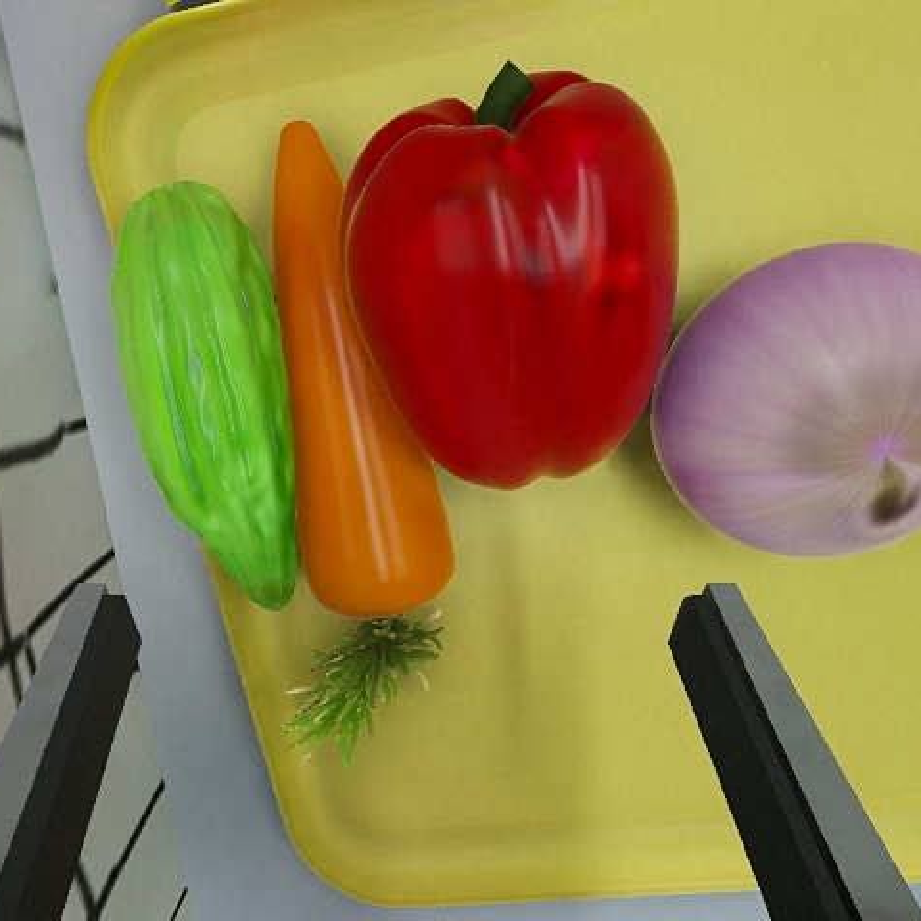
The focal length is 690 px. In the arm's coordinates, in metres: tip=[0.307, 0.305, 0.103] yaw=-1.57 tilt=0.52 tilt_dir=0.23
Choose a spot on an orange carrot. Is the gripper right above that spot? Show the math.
Orange carrot: pixel (400, 553)
Where the gripper would land: (436, 447)
Offset right in the picture ~ -0.008 m
Offset up in the picture ~ -0.022 m
Picture right, in the arm's axes = (cos(yaw), sin(yaw)) = (cos(-1.57), sin(-1.57)) = (0.001, -1.000)
Picture up, in the arm's axes = (-sin(yaw), cos(yaw)) = (1.000, 0.001)
Move = offset right * picture right + offset up * picture up = -0.008 * (0.001, -1.000) + (-0.022) * (1.000, 0.001) = (-0.022, 0.008) m
Goal = tip + move = (0.307, 0.305) + (-0.022, 0.008) = (0.285, 0.313) m
Length of the move = sqrt((-0.022)**2 + 0.008**2) = 0.023 m
Lined up (within 0.02 m)? 0.023 >= 0.02, so no
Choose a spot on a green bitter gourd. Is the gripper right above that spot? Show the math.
Green bitter gourd: pixel (206, 271)
Where the gripper would land: (436, 447)
Offset right in the picture ~ -0.061 m
Offset up in the picture ~ 0.055 m
Picture right, in the arm's axes = (cos(yaw), sin(yaw)) = (cos(-1.57), sin(-1.57)) = (0.001, -1.000)
Picture up, in the arm's axes = (-sin(yaw), cos(yaw)) = (1.000, 0.001)
Move = offset right * picture right + offset up * picture up = -0.061 * (0.001, -1.000) + 0.055 * (1.000, 0.001) = (0.055, 0.061) m
Goal = tip + move = (0.307, 0.305) + (0.055, 0.061) = (0.362, 0.366) m
Length of the move = sqrt(0.055**2 + 0.061**2) = 0.082 m
Lined up (within 0.02 m)? 0.082 >= 0.02, so no
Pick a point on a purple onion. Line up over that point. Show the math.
Purple onion: pixel (787, 365)
Where the gripper would land: (436, 447)
Offset right in the picture ~ 0.079 m
Offset up in the picture ~ 0.033 m
Picture right, in the arm's axes = (cos(yaw), sin(yaw)) = (cos(-1.57), sin(-1.57)) = (0.001, -1.000)
Picture up, in the arm's axes = (-sin(yaw), cos(yaw)) = (1.000, 0.001)
Move = offset right * picture right + offset up * picture up = 0.079 * (0.001, -1.000) + 0.033 * (1.000, 0.001) = (0.033, -0.079) m
Goal = tip + move = (0.307, 0.305) + (0.033, -0.079) = (0.340, 0.226) m
Length of the move = sqrt(0.033**2 + (-0.079)**2) = 0.086 m
Lined up before moving (within 0.02 m)? 0.086 >= 0.02, so no
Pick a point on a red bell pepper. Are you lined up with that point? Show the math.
Red bell pepper: pixel (511, 250)
Where the gripper would land: (436, 447)
Offset right in the picture ~ 0.016 m
Offset up in the picture ~ 0.056 m
Picture right, in the arm's axes = (cos(yaw), sin(yaw)) = (cos(-1.57), sin(-1.57)) = (0.001, -1.000)
Picture up, in the arm's axes = (-sin(yaw), cos(yaw)) = (1.000, 0.001)
Move = offset right * picture right + offset up * picture up = 0.016 * (0.001, -1.000) + 0.056 * (1.000, 0.001) = (0.056, -0.016) m
Goal = tip + move = (0.307, 0.305) + (0.056, -0.016) = (0.363, 0.289) m
Length of the move = sqrt(0.056**2 + (-0.016)**2) = 0.058 m
Lined up (within 0.02 m)? 0.058 >= 0.02, so no
